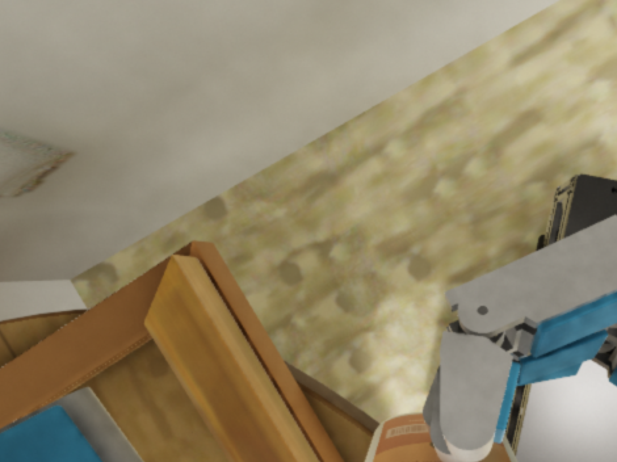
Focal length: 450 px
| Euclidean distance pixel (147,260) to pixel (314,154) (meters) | 0.482 |
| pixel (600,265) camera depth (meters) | 0.109 |
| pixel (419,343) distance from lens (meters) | 1.030 |
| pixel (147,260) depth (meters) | 1.237 |
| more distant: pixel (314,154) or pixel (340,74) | pixel (314,154) |
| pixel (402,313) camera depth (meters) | 1.048 |
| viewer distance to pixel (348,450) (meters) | 0.306 |
